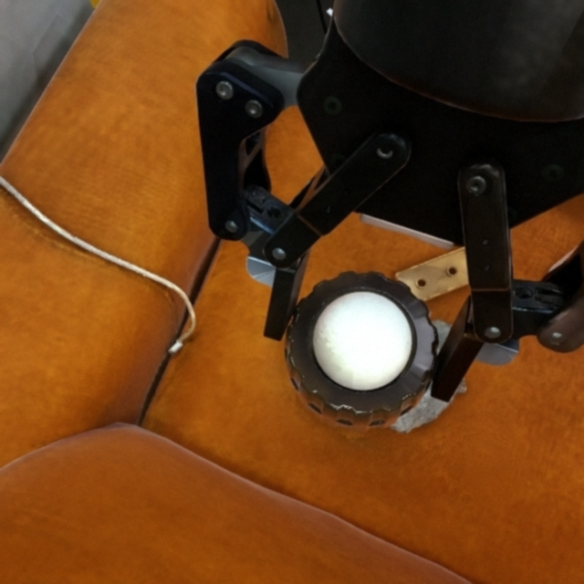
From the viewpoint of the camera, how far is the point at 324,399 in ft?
0.743

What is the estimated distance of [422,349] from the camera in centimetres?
23.1

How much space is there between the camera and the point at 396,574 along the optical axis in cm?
50.3

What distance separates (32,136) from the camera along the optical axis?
1.913 feet

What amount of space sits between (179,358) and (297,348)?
0.475 m

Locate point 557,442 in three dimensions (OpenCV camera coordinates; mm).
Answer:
(281, 158, 647)

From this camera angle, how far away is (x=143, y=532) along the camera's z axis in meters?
0.420

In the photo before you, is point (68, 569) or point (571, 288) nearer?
point (571, 288)

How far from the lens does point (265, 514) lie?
0.506m

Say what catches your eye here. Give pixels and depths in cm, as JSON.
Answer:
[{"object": "white cable", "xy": [189, 306], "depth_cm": 64.4}, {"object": "white ball", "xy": [364, 344], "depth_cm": 21.6}]

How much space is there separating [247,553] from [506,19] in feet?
1.362

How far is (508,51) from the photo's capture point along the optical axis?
0.122 meters

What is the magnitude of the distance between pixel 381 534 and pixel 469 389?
178 mm

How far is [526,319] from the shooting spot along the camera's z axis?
0.199 meters

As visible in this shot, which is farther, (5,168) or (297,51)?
(297,51)

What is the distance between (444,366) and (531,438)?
1.602ft

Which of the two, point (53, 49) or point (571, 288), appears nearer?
point (571, 288)

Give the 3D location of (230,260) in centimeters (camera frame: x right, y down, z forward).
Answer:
(-7.1, -3.6, 71.0)
